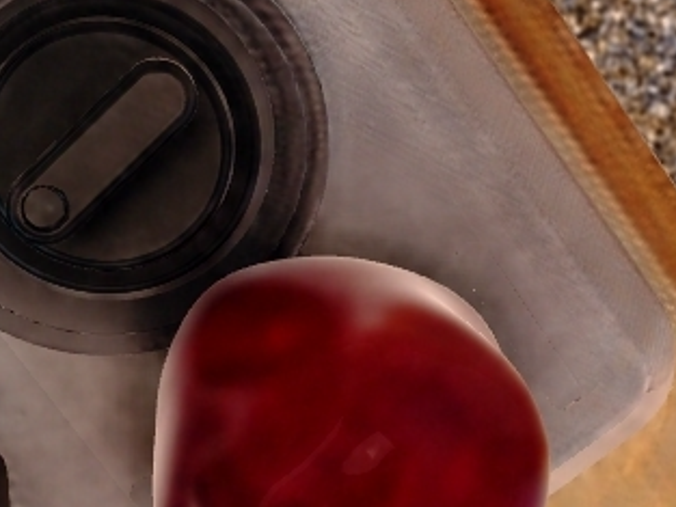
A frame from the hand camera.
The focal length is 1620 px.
Q: what is distance between the stove knob near (63, 175) and the point at (115, 262)
Give it in cm. Just the number.
A: 1.3
Q: How much distance separates the camera from the point at (508, 259) (cm)? Just the number.
A: 19.1
Q: The stove knob near (63, 175) is how far from the camera (cm)? Just the number.
A: 16.3
Q: Judging from the image, how far is the point at (188, 430) from the point at (24, 188) (cm)? Just the number.
A: 2.9
Q: the point at (506, 152) further from lens than the point at (24, 188)
Write 1 for yes and 0 for no.
A: 1
Q: What's the depth to the point at (37, 264) (cm)? Just the number.
A: 17.6
Q: Work out how far the point at (370, 370) is from the camera's viewpoint. Give it in cm. Just the number.
A: 15.3
